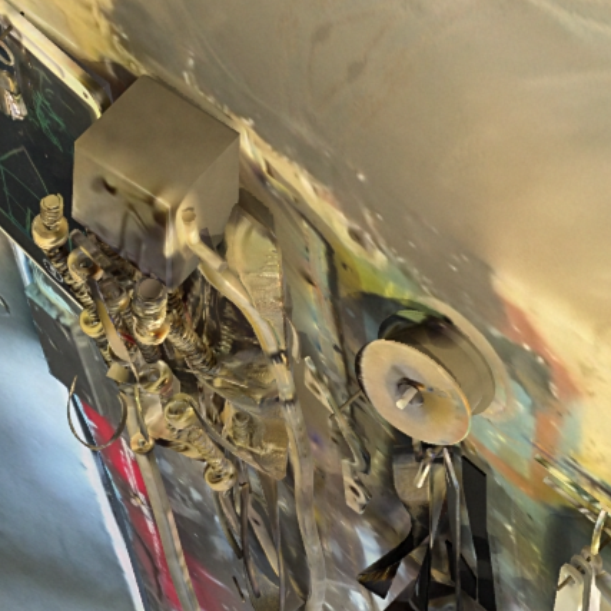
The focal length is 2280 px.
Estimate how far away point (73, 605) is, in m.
2.43
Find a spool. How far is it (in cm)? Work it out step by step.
Position in the image: (455, 382)
Edge pixels: (377, 337), (472, 416)
Apparent size = √((472 - 377)² + (416 - 337)²) = 124 px
Physical size ≈ 6.6 cm
Depth = focal length · physical size / apparent size = 2280 · 6.6 / 124 = 121.4 cm
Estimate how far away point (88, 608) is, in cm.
241.8
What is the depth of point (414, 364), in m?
1.23
